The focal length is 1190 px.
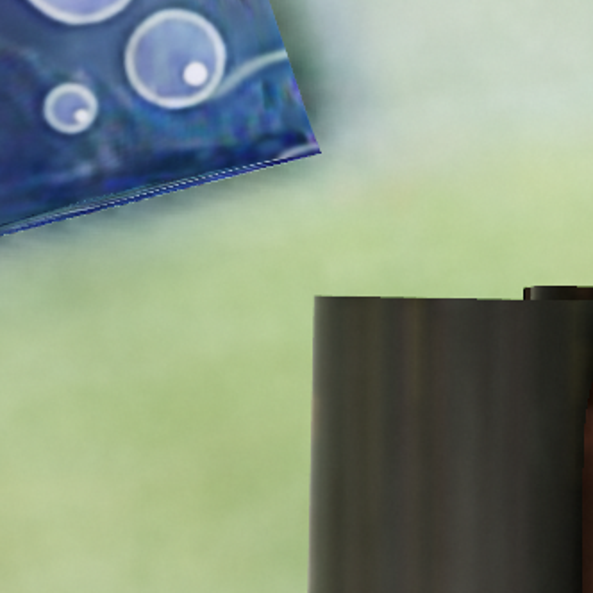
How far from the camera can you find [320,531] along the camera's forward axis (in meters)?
0.05

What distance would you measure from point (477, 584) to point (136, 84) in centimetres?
16.7

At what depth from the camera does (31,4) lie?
187 millimetres

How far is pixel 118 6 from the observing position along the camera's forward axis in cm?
19.2

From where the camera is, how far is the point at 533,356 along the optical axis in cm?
4.3

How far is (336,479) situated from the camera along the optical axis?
45 millimetres

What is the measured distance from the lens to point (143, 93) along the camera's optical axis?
0.660 feet

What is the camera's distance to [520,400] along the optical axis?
4.3cm

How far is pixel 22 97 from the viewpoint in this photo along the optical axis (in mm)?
194

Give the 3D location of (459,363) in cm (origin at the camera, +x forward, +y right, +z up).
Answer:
(4.3, 0.6, -0.2)

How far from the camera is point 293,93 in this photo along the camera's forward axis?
208 millimetres

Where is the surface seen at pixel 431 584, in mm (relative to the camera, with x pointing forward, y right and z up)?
(43, 5, -10)

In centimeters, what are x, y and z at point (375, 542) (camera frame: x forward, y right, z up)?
(4.4, 0.3, -0.9)
